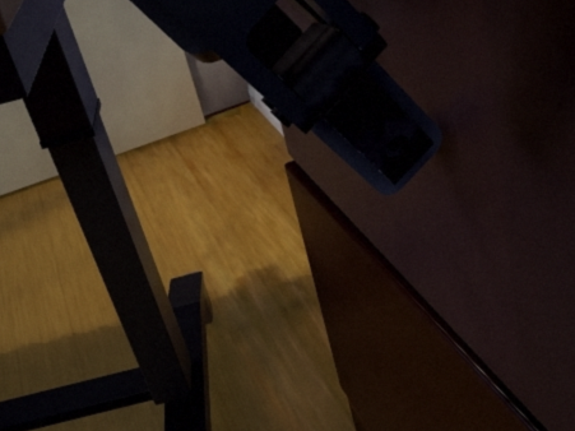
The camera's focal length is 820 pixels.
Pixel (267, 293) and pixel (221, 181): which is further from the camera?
pixel (221, 181)
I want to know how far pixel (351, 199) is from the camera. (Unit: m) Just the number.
0.37
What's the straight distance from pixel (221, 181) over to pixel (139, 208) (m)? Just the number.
0.22
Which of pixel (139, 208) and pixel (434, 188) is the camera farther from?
pixel (139, 208)
